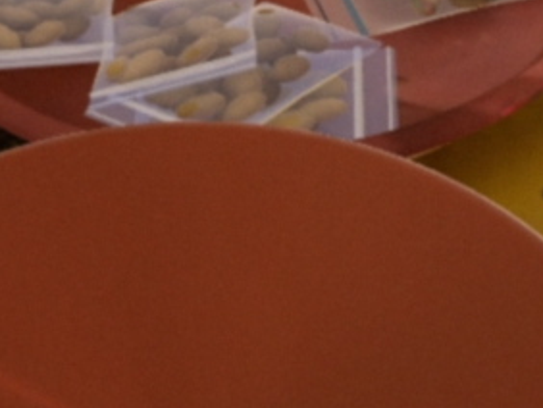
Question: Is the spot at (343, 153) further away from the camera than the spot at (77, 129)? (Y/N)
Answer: N

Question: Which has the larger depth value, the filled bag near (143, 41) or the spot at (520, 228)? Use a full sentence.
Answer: Checking the filled bag near (143, 41) against the spot at (520, 228), the farther from the camera turns out to be the filled bag near (143, 41).

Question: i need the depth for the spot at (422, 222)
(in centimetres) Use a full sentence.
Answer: From the viewpoint of this photo, the spot at (422, 222) is 66.9cm away.

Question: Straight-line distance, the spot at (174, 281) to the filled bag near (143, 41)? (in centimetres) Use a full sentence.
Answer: The filled bag near (143, 41) lies at a distance from the spot at (174, 281) of about 18.7cm.

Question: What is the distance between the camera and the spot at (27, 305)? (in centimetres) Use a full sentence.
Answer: The z-distance from the camera to the spot at (27, 305) is 65.0cm.

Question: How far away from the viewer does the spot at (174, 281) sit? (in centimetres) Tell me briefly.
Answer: The depth of the spot at (174, 281) is 65.5cm.

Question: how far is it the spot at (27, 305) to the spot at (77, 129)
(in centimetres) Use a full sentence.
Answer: The actual distance between the spot at (27, 305) and the spot at (77, 129) is close to 17.3cm.

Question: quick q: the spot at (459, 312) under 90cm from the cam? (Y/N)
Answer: Y

